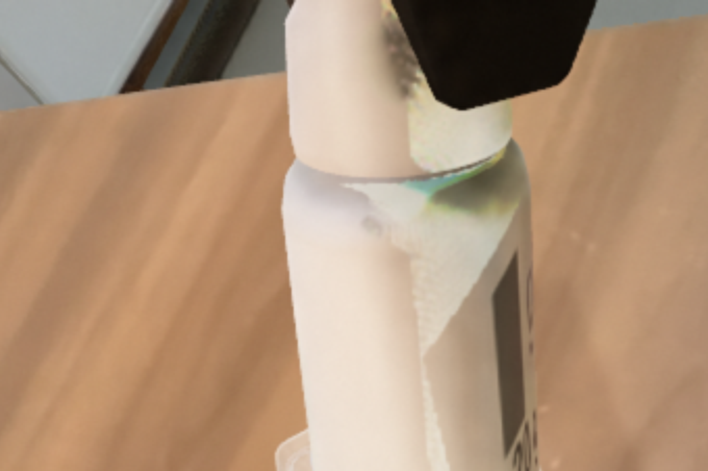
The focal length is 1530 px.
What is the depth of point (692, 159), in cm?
45.2
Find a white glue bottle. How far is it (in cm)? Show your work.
Pixel: (434, 374)
Opposite edges: (306, 407), (537, 384)
Span in the image = sqrt((537 - 306)^2 + (407 - 384)^2) = 232 px
Actual span ≈ 2.6 cm
Distance from the camera = focal length * actual span / span in the image = 1530 * 2.6 / 232 = 17.1 cm
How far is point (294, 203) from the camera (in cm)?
16.0
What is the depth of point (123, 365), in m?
0.545
